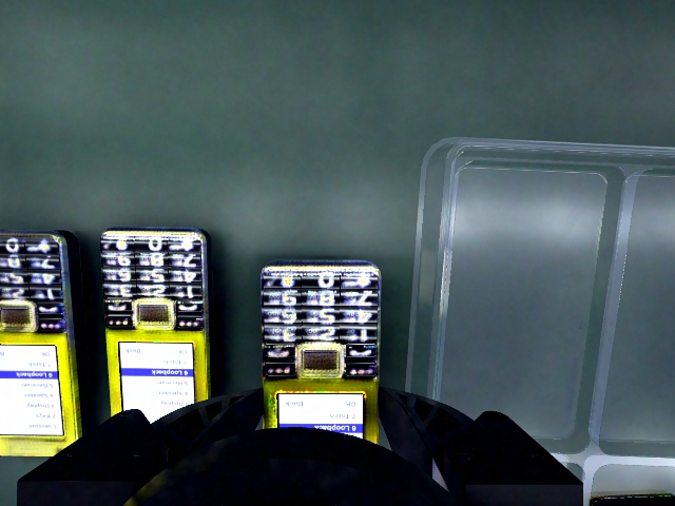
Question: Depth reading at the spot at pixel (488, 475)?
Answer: 6.6 centimetres

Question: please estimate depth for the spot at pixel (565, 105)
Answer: 16.7 centimetres

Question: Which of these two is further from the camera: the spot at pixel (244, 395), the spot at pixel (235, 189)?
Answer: the spot at pixel (235, 189)

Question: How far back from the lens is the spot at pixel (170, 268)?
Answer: 16.3 centimetres

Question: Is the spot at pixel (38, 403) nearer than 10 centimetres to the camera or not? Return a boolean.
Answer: false

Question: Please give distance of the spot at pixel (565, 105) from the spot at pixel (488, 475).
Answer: 18.6 centimetres

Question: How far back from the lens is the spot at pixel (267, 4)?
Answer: 16.2 centimetres

